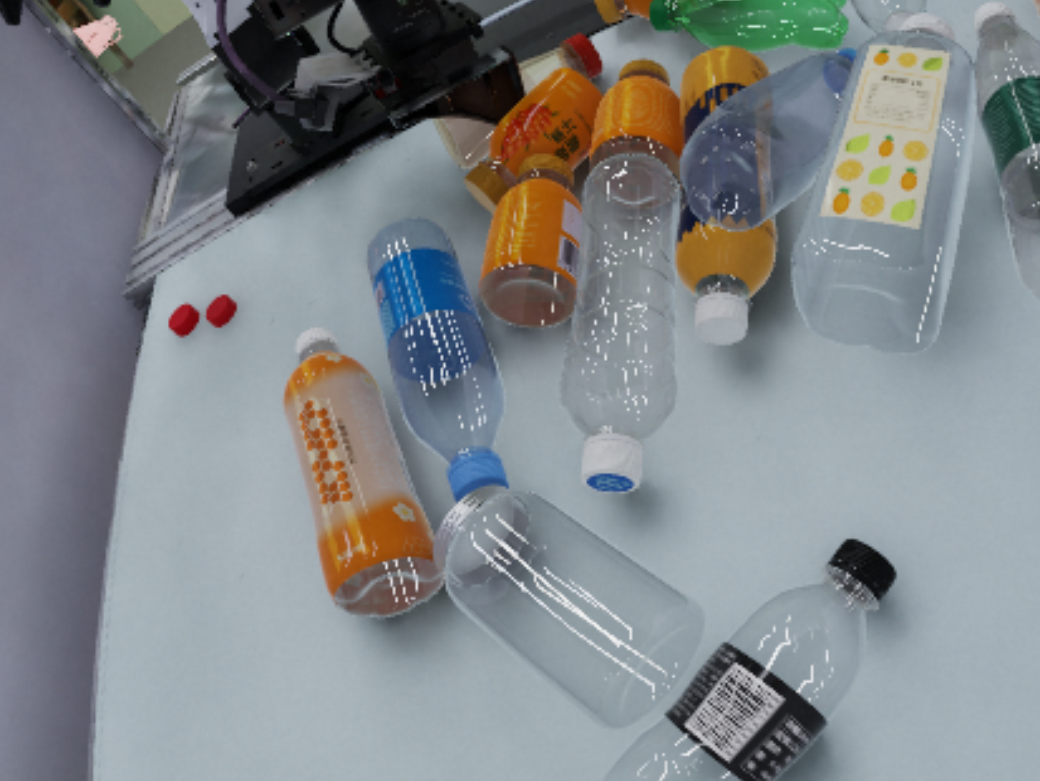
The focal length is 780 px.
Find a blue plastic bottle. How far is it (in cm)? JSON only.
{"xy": [459, 406], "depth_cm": 43.5}
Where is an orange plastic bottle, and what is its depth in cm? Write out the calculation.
Position in the image: (525, 228)
Endpoints: (486, 242), (578, 250)
Apparent span = √((578 − 486)² + (250 − 242)²) = 92 px
Physical span ≈ 5.9 cm
Distance from the camera = focal length × physical span ÷ apparent span = 780 × 5.9 ÷ 92 = 50.0 cm
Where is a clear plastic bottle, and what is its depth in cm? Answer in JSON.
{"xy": [789, 147], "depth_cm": 37.2}
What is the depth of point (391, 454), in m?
0.46
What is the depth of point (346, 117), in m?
0.77
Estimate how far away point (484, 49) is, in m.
0.77
